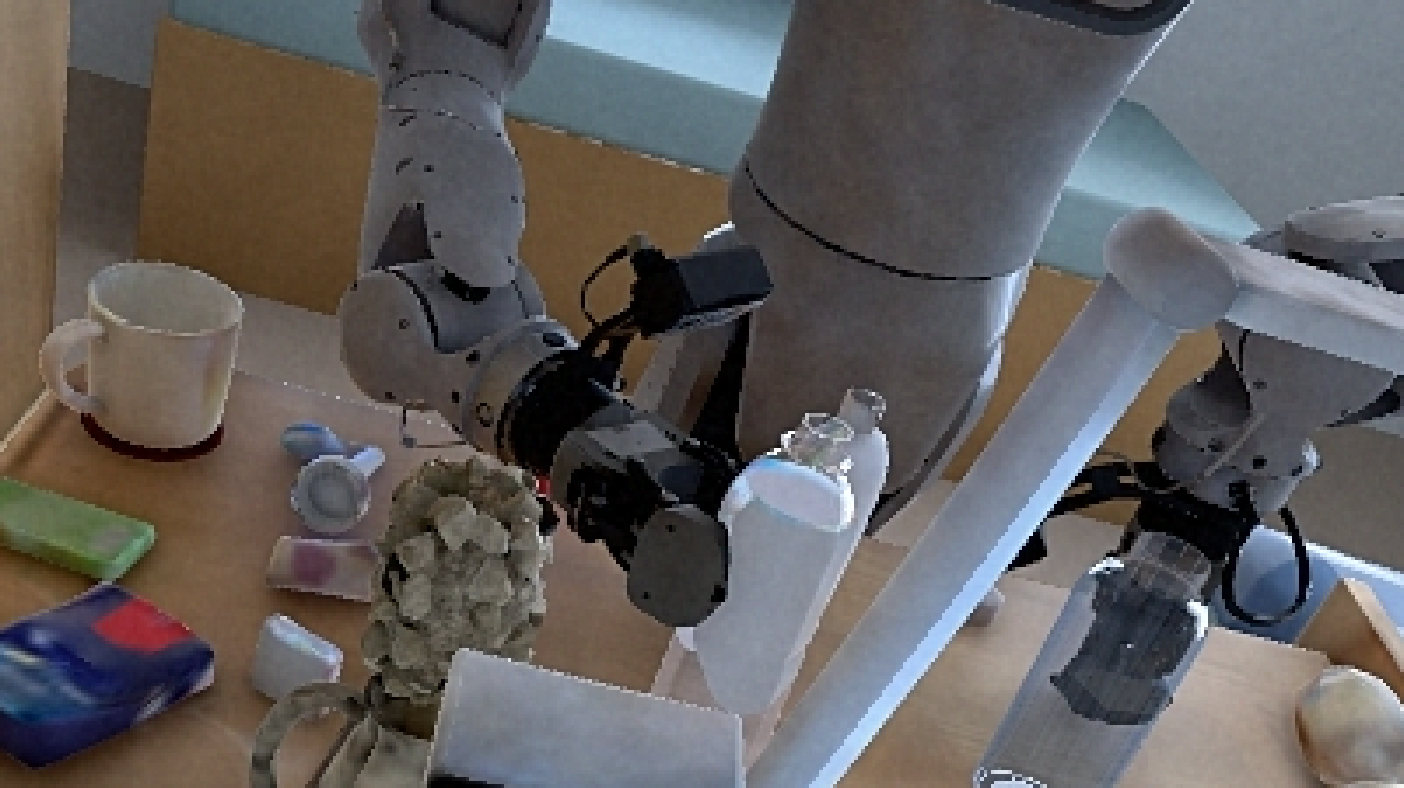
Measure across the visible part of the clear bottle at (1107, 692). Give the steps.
True span ≈ 6.7 cm
Edge pixels: (1036, 655), (1158, 720)
Span in pixels = √((1158 − 1036)² + (720 − 655)²) = 138 px
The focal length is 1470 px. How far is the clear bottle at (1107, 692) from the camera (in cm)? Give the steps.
Depth = focal length × true span / span in pixels = 1470 × 6.7 / 138 = 71.4 cm
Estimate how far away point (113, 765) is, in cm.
65.7
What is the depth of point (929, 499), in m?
2.796
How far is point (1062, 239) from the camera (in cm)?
261.0
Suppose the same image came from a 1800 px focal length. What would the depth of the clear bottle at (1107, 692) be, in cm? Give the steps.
Depth = focal length × true span / span in pixels = 1800 × 6.7 / 138 = 87.4 cm
